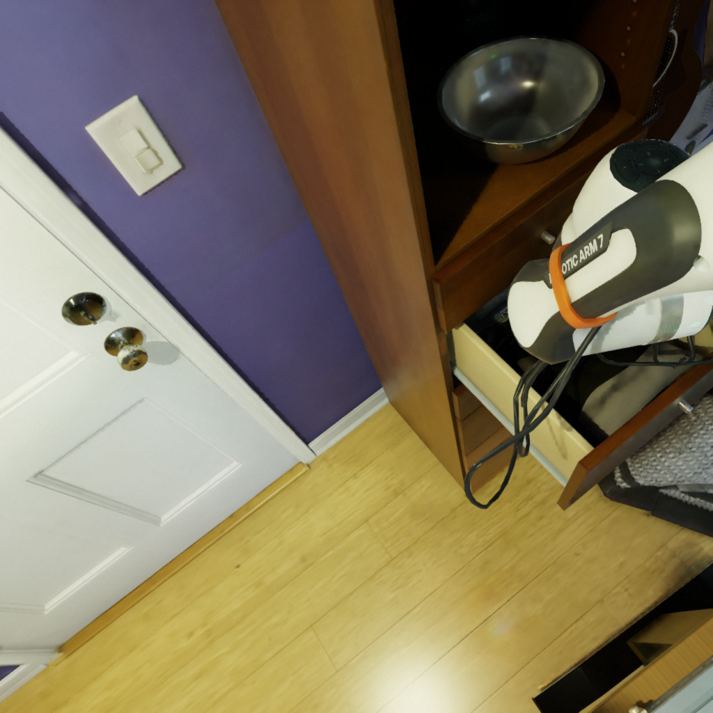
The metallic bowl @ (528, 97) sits 73.7 centimeters from the camera.
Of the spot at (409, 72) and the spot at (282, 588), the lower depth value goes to the spot at (409, 72).
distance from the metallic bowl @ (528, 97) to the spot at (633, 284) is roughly 50.2 centimeters
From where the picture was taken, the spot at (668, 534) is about 143.7 centimeters away.
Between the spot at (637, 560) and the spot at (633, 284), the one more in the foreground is the spot at (633, 284).
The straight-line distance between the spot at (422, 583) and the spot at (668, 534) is 67.5 centimeters.
